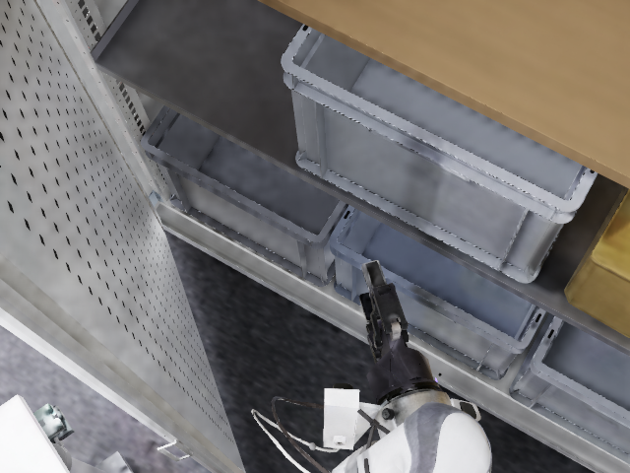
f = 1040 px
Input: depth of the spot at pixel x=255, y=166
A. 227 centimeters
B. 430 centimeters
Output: A
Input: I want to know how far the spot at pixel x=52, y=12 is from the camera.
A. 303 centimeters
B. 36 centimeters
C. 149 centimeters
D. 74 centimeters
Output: C
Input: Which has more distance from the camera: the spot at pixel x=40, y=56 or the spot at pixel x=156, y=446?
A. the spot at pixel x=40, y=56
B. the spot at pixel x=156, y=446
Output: B
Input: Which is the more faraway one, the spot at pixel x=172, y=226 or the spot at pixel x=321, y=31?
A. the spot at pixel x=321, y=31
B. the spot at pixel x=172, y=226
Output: B
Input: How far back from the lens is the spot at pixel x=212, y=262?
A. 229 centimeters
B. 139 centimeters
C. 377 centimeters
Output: A
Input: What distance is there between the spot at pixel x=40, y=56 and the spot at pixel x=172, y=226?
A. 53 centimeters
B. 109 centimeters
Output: B
